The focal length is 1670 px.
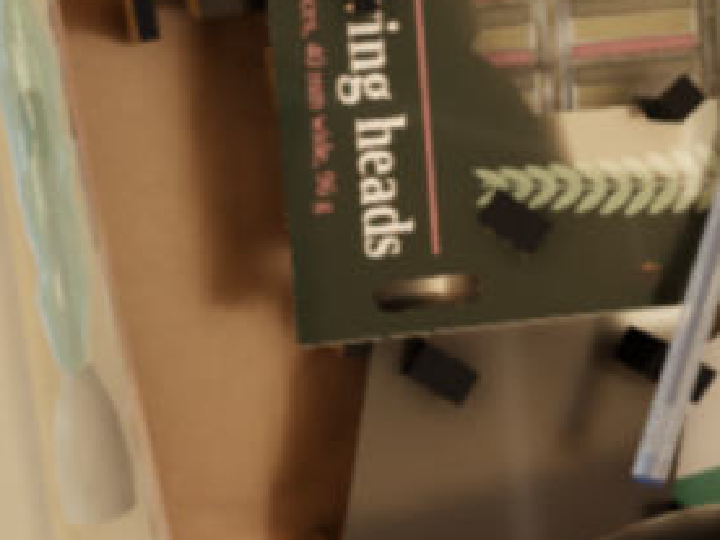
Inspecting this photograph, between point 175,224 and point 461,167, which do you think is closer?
point 461,167

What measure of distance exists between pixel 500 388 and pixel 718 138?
0.317 ft

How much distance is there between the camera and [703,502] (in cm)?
51.7

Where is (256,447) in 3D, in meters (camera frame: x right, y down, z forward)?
(-0.033, 0.056, 0.527)

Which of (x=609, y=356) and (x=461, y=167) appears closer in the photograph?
(x=461, y=167)

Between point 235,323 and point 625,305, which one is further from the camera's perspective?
point 235,323

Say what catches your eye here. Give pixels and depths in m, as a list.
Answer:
- pen (705, 294): 0.460 m

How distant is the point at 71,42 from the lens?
1.629 ft

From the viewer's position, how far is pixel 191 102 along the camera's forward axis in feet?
1.66

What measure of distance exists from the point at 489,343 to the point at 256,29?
0.12m

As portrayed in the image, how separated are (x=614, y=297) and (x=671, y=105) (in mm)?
62

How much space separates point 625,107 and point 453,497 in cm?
12.5

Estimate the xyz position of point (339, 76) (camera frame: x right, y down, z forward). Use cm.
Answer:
(-0.6, -5.2, 45.3)

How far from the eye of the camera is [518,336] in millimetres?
491

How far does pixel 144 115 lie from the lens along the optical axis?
0.50 metres

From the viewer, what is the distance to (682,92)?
0.45m

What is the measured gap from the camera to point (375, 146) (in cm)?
45.8

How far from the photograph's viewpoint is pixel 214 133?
0.51 meters
